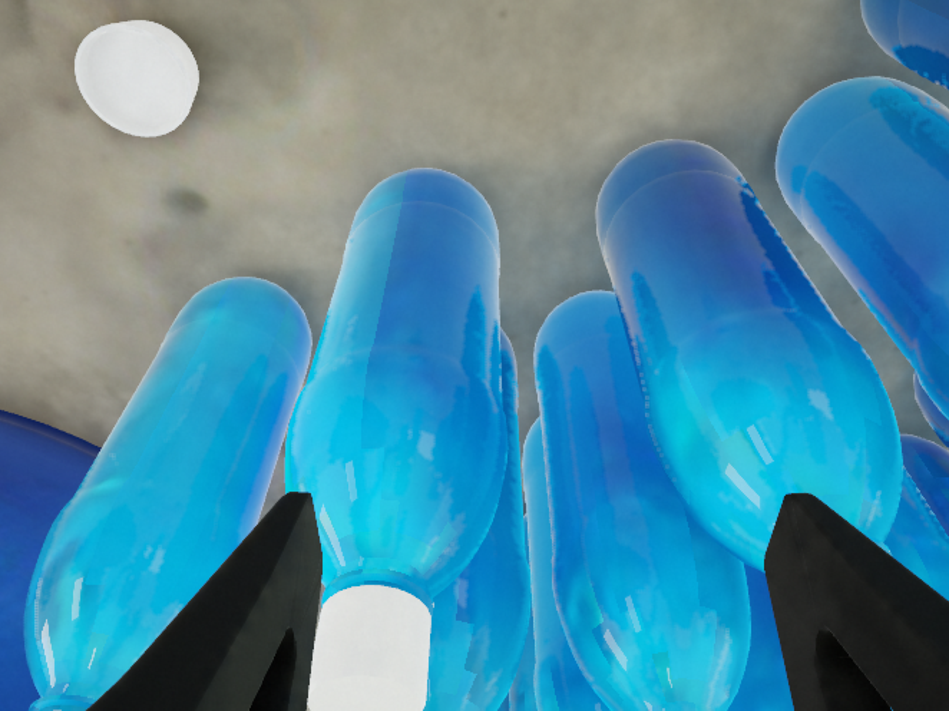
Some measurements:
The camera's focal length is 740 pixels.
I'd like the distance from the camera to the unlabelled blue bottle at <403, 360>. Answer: around 24.2 centimetres
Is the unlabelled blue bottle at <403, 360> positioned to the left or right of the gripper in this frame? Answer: left
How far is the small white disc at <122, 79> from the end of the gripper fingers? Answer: around 33.9 centimetres
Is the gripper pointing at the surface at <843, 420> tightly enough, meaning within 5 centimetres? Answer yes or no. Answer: no
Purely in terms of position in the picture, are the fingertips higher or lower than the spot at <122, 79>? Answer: lower
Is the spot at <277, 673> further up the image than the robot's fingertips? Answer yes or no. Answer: no
